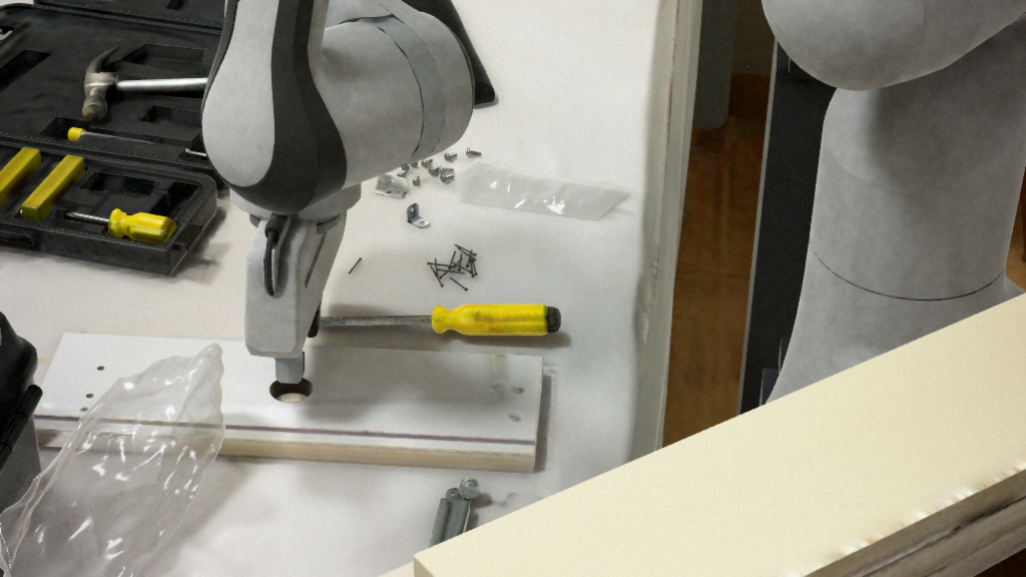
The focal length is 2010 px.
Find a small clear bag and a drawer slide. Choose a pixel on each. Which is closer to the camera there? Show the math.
Small clear bag: at (537, 190), depth ≈ 161.1 cm
Drawer slide: at (447, 526), depth ≈ 127.4 cm
Comparison: 127.4 < 161.1
Closer to the camera: drawer slide
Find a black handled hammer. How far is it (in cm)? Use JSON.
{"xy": [94, 109], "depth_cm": 164.9}
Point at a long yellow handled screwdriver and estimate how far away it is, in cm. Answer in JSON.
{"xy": [501, 322], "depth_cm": 144.7}
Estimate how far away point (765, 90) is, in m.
2.983
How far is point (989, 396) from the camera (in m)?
0.674
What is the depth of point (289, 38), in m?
1.135
